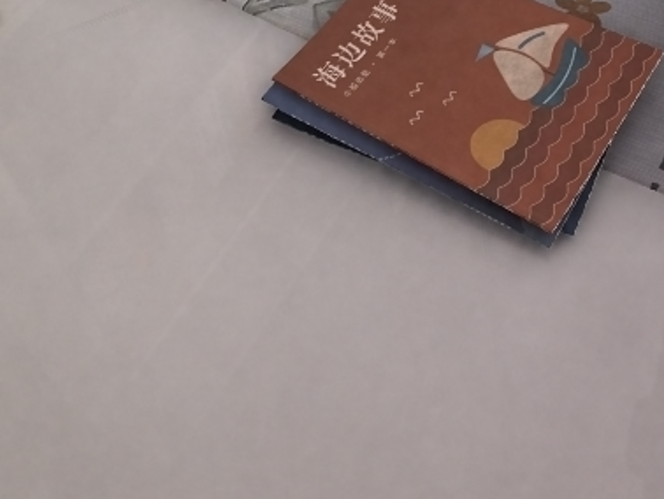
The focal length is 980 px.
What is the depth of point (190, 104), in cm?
72.5
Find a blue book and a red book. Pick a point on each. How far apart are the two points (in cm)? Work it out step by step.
Blue book: pixel (283, 99), depth ~ 69.7 cm
Red book: pixel (515, 99), depth ~ 68.8 cm
Difference across the image ~ 16.3 cm
Depth difference = 69.7 - 68.8 = 0.9 cm
Distance = sqrt(difference across the image**2 + depth difference**2) = sqrt(16.3**2 + 0.9**2) = 16.3 cm
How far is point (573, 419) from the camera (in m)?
0.57
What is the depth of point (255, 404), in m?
0.58
